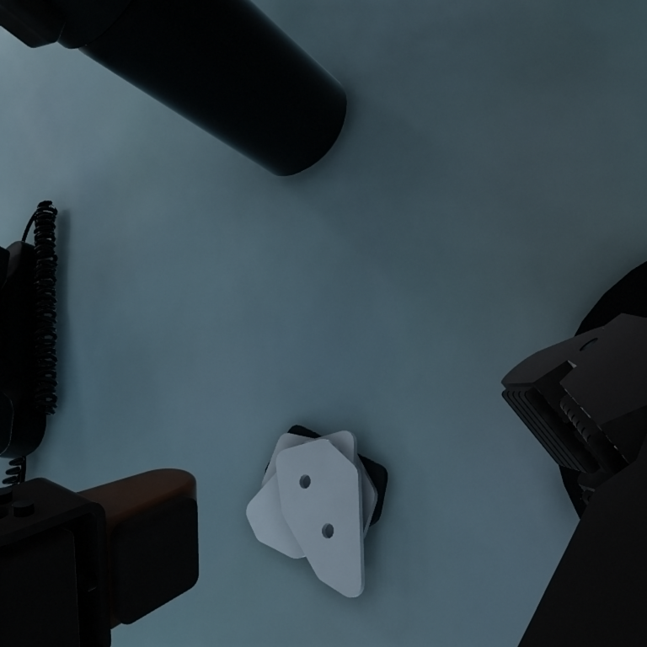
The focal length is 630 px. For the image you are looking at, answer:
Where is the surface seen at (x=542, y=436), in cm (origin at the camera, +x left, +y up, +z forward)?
(-4.7, -2.5, 13.6)

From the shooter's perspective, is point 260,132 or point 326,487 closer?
point 326,487

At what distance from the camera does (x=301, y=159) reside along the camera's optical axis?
37.8 centimetres

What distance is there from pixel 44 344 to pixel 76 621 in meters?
0.421

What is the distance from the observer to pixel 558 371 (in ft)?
0.402

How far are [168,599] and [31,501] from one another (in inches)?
1.55

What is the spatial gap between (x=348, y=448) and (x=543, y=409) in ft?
0.609

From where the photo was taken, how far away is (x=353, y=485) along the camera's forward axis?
291 millimetres

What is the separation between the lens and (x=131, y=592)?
0.129 meters

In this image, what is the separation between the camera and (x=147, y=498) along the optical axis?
0.137 m

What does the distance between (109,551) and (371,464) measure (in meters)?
0.187

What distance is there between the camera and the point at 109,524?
0.127 metres

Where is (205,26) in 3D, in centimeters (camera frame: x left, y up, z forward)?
(5.6, 14.1, 29.7)

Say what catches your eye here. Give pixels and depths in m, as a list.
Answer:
- black coiled phone cord [45, 232]: 0.538 m
- black bottle [189, 57]: 0.301 m

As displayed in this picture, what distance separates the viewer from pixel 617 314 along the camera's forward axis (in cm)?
24.7

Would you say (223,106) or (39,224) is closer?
(223,106)

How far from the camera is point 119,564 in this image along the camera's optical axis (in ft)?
0.415

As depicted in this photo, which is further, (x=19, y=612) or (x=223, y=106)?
(x=223, y=106)
